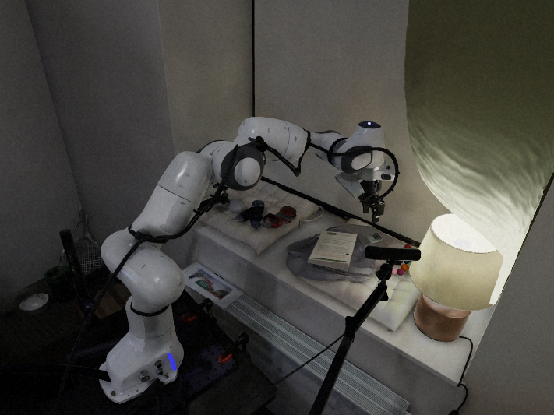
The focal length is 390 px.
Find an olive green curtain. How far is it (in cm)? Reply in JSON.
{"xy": [503, 124], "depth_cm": 90.0}
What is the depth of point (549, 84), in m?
0.82
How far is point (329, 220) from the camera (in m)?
1.78
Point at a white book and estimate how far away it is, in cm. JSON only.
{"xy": [340, 251], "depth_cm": 137.0}
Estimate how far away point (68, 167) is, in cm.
232.7
